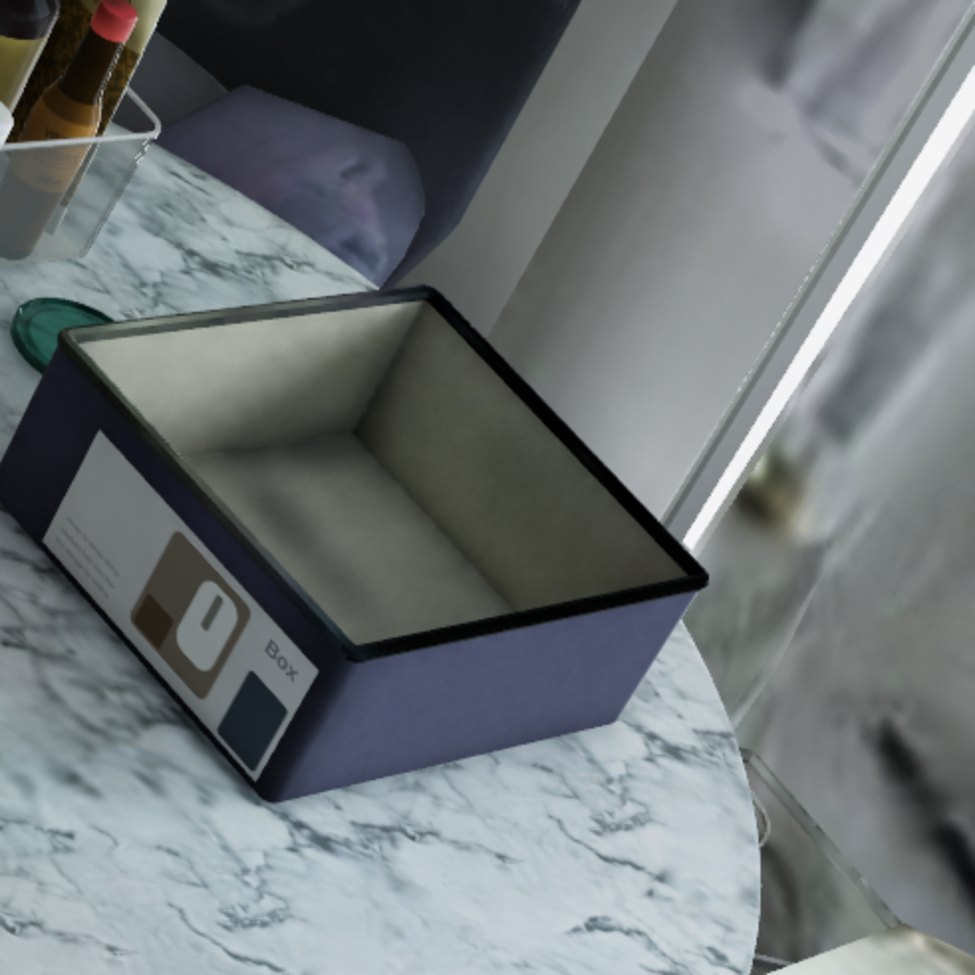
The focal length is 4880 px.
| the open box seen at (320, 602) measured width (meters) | 0.3 |
